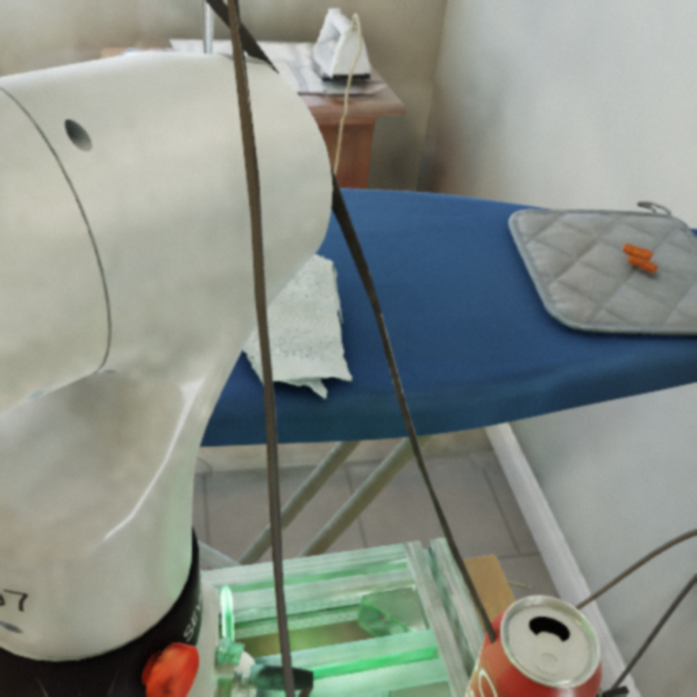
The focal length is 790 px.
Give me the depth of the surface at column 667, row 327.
roughly 0.75 meters
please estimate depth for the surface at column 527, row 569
roughly 1.62 meters
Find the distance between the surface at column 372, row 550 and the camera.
roughly 0.60 meters
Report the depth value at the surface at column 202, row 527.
roughly 1.63 meters
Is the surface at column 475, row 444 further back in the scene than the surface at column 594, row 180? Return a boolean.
true
